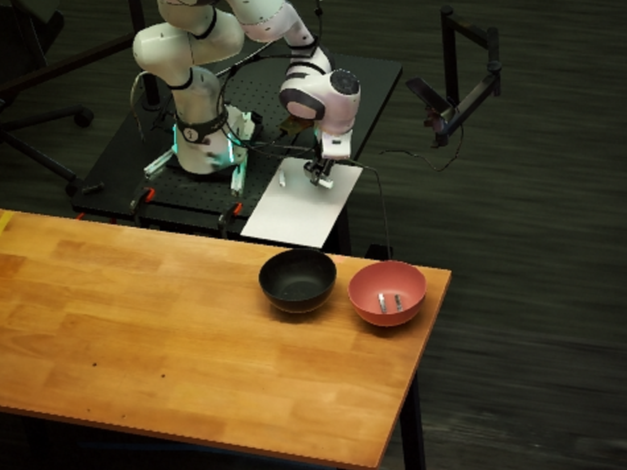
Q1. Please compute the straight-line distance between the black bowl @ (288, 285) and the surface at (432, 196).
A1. 1.42 m.

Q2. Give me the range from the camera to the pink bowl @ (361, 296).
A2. 4.12 m.

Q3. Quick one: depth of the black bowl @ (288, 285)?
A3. 4.20 m.

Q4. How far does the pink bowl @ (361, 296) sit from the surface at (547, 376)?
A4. 0.98 m.

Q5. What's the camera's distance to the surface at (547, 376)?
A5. 4.93 m.

